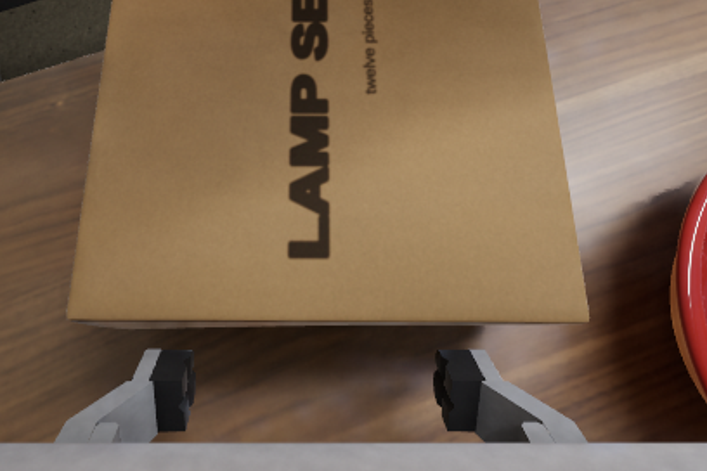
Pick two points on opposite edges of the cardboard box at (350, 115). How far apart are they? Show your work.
Actual size ≈ 14.9 cm
Endpoints: (95, 115), (557, 115)
Apparent size = 557 − 95 = 462 px
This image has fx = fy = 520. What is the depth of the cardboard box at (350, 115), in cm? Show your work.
Distance from the camera = focal length × actual size ÷ apparent size = 520 × 14.9 ÷ 462 = 16.8 cm
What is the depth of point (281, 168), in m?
0.161
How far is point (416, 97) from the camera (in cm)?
16.8
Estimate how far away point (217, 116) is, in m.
0.167
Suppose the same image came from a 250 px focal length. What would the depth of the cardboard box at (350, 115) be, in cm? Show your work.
Distance from the camera = focal length × actual size ÷ apparent size = 250 × 14.9 ÷ 462 = 8.1 cm
